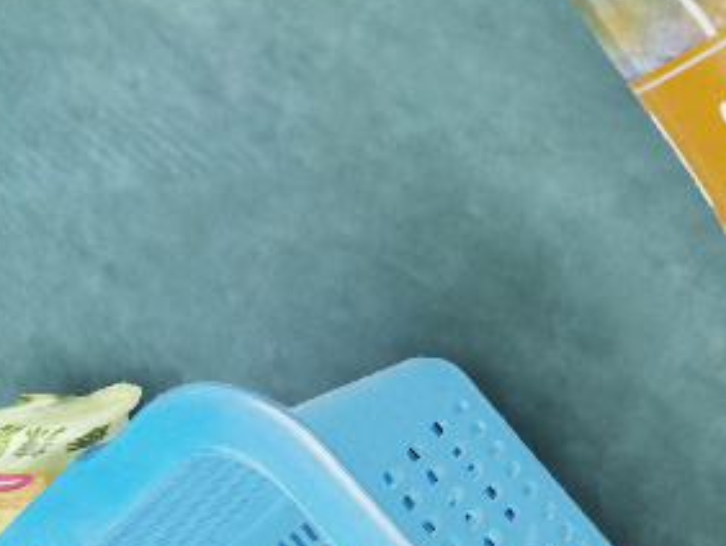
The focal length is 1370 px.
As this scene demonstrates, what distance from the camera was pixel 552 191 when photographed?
363 millimetres

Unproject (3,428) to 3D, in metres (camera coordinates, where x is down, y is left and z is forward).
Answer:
(0.053, 0.120, 0.469)

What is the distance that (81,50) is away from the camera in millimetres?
437

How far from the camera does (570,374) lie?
38.3 centimetres

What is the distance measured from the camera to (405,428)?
0.36 m

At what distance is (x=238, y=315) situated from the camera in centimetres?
44.6

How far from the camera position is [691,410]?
36.6cm

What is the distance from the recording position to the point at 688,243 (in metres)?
0.35

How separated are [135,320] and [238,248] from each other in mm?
60

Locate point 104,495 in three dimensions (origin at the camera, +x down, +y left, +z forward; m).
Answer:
(0.056, 0.064, 0.345)

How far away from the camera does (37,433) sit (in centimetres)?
45.8

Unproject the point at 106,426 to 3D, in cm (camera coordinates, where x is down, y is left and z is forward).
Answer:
(5.1, 8.4, 45.9)

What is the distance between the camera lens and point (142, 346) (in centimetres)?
47.7

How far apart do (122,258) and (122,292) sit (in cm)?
1.3

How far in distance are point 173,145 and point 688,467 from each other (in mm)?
185

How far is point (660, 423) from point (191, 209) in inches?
6.42
